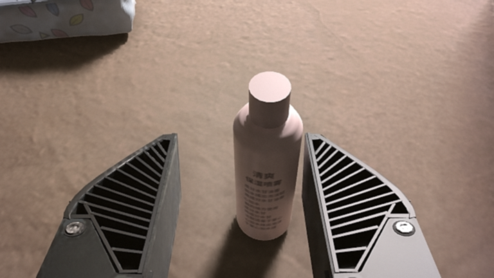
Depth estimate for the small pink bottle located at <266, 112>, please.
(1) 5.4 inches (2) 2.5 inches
1
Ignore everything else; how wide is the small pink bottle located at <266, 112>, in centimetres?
2.0 centimetres
